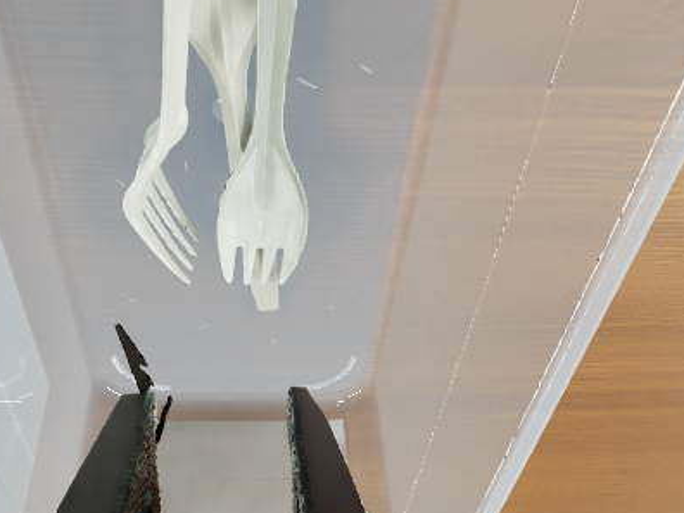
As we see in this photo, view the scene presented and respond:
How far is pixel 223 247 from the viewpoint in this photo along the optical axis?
0.213m

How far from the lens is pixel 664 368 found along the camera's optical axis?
317 mm

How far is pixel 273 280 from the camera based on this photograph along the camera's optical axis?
0.250 m

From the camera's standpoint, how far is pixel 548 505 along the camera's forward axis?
0.398 metres

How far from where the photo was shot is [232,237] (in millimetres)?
209

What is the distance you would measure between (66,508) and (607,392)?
284 millimetres

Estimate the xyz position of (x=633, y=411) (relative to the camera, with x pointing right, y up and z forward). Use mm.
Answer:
(127, -69, 339)

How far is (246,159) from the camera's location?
0.201 m

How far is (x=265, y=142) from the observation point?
203mm

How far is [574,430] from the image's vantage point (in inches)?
13.66

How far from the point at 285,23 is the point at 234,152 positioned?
0.141ft

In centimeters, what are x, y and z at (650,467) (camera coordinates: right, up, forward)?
(14.8, -10.3, 37.6)
